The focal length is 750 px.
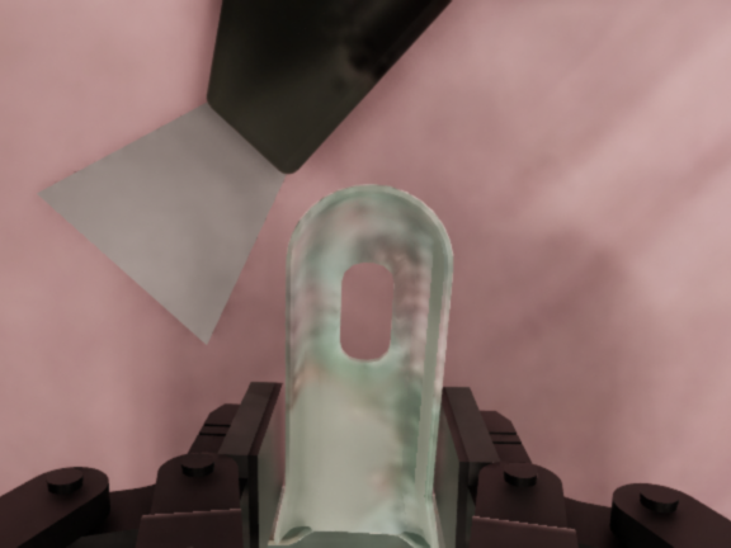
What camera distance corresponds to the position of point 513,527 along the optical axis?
89 millimetres

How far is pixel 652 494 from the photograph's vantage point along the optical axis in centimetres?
10.6

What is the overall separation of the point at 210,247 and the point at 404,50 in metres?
0.08

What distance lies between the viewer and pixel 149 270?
22.8 centimetres

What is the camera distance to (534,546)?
8.6 cm

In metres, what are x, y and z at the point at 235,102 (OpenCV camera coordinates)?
(-0.035, -0.047, 0.202)

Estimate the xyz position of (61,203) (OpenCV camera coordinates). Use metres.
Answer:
(-0.092, -0.021, 0.222)

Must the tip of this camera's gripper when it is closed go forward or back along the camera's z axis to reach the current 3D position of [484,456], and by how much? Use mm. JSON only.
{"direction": "back", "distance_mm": 30}

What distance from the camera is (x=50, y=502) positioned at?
0.331 feet

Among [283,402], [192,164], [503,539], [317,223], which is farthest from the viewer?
[192,164]

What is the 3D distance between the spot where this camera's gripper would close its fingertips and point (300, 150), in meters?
0.09

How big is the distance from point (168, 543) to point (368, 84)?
0.480ft

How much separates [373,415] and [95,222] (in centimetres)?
12.1

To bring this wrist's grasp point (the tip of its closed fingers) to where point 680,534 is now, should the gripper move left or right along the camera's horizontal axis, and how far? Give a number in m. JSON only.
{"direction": "right", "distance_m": 0.042}

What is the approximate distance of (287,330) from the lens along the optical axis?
0.14 meters

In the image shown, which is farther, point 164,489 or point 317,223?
point 317,223

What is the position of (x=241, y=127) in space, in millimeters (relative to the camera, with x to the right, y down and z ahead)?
(-34, -40, 204)

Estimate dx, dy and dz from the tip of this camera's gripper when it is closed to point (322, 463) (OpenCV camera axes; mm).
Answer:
(-7, 5, 1)

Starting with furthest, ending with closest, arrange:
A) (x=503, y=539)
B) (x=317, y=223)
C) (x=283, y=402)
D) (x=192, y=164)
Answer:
(x=192, y=164)
(x=283, y=402)
(x=317, y=223)
(x=503, y=539)

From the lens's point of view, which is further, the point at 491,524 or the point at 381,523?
the point at 381,523

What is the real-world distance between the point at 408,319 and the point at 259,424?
0.03 metres

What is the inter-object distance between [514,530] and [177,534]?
0.04 m

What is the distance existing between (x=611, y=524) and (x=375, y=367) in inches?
2.06

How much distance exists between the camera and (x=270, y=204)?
22.4 cm

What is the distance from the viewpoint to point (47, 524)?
0.10m

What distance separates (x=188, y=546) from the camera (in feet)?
0.27

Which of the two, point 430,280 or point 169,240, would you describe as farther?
point 169,240
